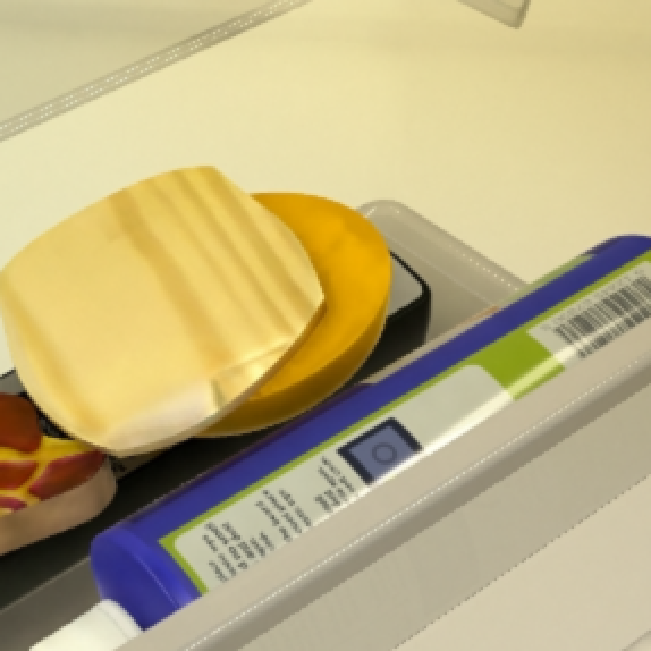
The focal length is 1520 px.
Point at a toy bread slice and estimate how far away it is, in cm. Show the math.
Position in the image: (180, 341)
Edges: (25, 390), (289, 231)
Apparent size = sqrt((289 - 25)**2 + (390 - 231)**2) = 308 px
Actual size ~ 6.7 cm
Distance from the camera = focal length * actual size / apparent size = 1520 * 6.7 / 308 = 33.1 cm
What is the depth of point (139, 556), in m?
0.274
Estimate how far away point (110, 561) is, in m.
0.284
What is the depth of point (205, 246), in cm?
33.6
